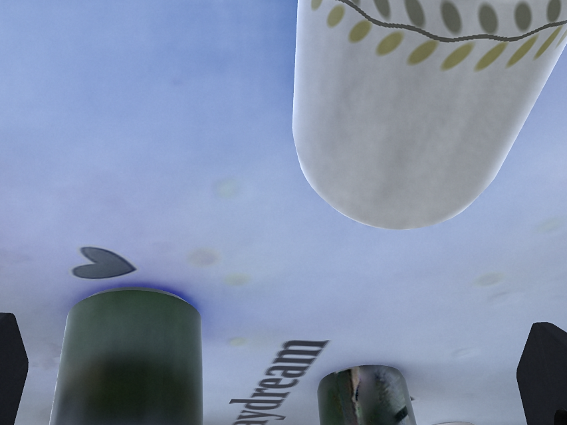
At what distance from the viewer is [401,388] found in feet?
1.306

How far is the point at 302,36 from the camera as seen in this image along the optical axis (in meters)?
0.135

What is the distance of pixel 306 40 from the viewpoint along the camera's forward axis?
0.134m

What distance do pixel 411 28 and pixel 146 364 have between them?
0.674ft

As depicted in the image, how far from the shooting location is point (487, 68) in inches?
4.51

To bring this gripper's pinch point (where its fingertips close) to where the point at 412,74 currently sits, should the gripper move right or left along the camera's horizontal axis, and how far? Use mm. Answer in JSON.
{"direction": "right", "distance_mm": 27}

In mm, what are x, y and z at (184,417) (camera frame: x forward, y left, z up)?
(264, 44, -92)

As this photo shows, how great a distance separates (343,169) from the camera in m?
0.149

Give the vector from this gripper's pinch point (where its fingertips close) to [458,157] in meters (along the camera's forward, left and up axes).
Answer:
(0.029, -0.042, 0.037)

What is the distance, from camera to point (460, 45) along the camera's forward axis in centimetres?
11.0

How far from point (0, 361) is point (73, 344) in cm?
18.8

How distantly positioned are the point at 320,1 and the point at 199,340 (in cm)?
21.7

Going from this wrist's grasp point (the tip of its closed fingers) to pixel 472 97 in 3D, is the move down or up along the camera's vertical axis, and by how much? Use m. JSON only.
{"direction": "up", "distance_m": 0.047}

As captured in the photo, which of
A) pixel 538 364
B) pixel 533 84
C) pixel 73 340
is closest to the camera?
pixel 538 364

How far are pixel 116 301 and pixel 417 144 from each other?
7.65 inches

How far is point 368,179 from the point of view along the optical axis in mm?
147

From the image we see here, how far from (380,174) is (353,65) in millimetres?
31

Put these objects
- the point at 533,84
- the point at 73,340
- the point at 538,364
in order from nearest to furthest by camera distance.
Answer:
the point at 538,364 → the point at 533,84 → the point at 73,340

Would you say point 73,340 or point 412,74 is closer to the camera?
point 412,74

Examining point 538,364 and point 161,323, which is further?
point 161,323

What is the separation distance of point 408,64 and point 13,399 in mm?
96

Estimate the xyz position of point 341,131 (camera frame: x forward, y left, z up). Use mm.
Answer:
(139, -14, 19)

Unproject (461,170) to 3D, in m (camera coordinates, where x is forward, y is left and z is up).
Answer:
(0.142, -0.043, 0.010)

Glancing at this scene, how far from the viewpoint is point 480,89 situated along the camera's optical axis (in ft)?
0.392

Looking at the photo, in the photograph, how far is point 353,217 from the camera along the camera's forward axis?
16.5cm

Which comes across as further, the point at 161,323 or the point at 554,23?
the point at 161,323

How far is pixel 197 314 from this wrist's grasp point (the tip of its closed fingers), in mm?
204
